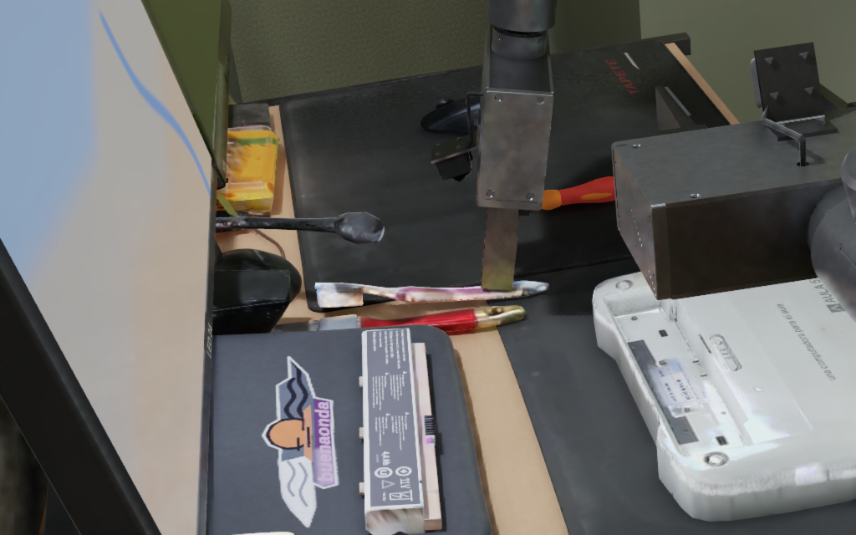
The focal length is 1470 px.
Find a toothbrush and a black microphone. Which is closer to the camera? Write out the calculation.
Toothbrush: pixel (332, 291), depth ≈ 110.9 cm
Black microphone: pixel (361, 234), depth ≈ 99.8 cm
Depths: 99.8 < 110.9
Answer: black microphone
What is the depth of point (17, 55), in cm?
68.9
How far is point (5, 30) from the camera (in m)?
0.684
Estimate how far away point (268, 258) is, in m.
1.165
